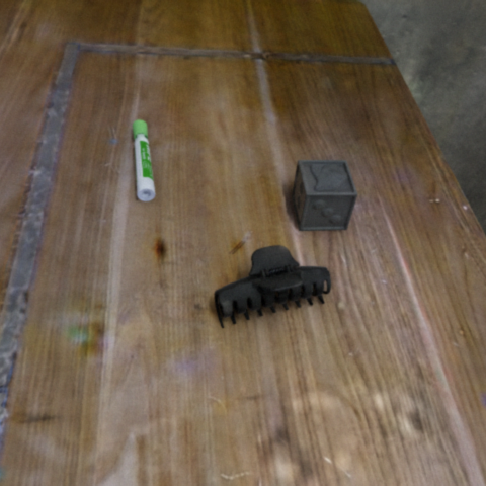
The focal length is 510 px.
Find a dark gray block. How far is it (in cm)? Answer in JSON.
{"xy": [318, 192], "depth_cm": 50.2}
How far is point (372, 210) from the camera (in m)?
0.575
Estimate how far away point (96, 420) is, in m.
0.380
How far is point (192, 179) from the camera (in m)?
0.569
